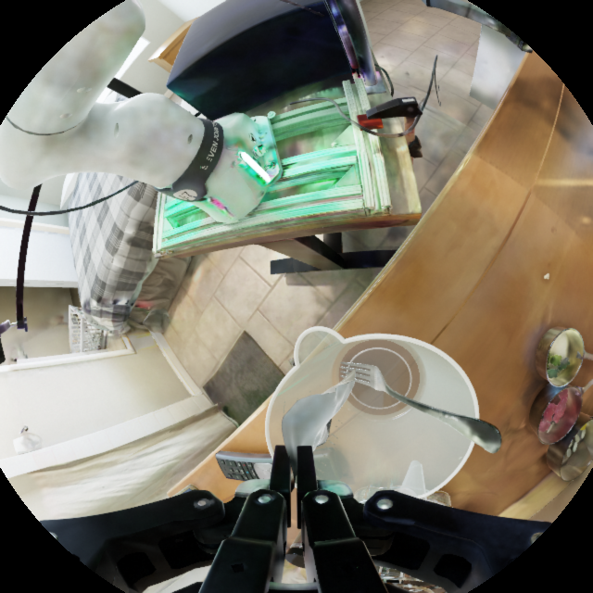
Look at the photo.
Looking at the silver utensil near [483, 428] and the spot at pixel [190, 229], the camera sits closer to the silver utensil near [483, 428].
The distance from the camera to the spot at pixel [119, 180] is 92.7 cm.
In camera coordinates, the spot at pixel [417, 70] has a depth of 88.9 cm.
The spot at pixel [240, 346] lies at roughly 136.0 cm from the camera.
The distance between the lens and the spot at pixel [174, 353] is 162.5 cm.
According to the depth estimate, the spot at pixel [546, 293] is 14.9 cm from the camera.
